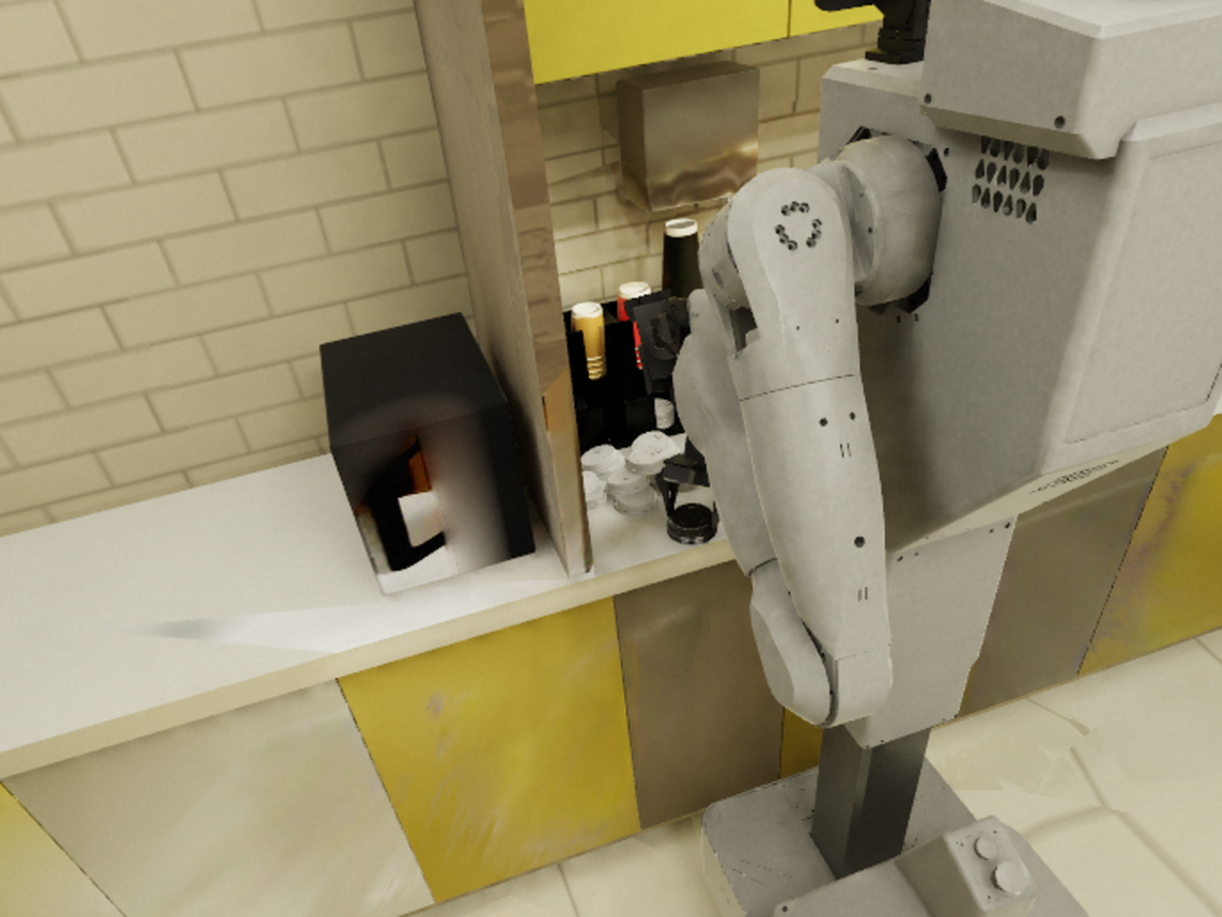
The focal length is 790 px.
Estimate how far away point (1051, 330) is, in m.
0.621
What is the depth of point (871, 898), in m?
1.246
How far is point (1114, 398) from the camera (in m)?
0.653
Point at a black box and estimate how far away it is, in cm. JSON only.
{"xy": [423, 448], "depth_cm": 113.5}
